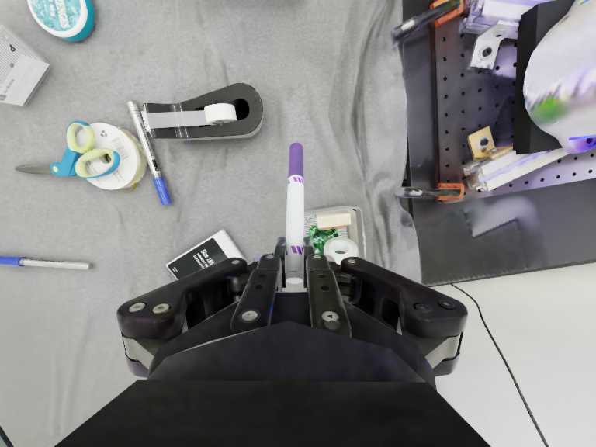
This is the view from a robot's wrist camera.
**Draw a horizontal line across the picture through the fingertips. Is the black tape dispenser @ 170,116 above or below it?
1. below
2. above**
2

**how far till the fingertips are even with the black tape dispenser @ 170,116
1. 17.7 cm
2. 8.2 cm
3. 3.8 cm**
1

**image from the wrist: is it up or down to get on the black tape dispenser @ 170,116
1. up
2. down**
1

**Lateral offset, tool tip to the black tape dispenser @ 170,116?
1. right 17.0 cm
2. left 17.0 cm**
2

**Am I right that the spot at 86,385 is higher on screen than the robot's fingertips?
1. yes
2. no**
2

